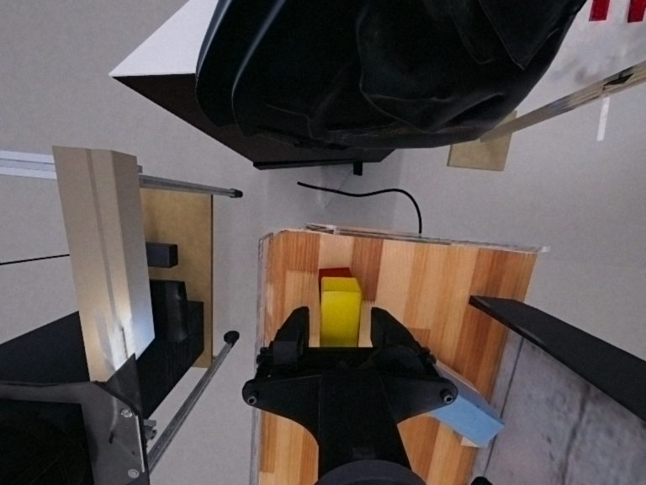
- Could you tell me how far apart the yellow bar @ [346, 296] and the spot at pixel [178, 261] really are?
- 60.4 cm.
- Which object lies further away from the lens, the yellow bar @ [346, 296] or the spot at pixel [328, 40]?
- The spot at pixel [328, 40].
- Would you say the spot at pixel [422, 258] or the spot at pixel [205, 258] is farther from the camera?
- The spot at pixel [205, 258].
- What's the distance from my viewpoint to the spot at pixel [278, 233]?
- 20.0 cm.
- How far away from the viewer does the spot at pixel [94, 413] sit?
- 17.7 cm.
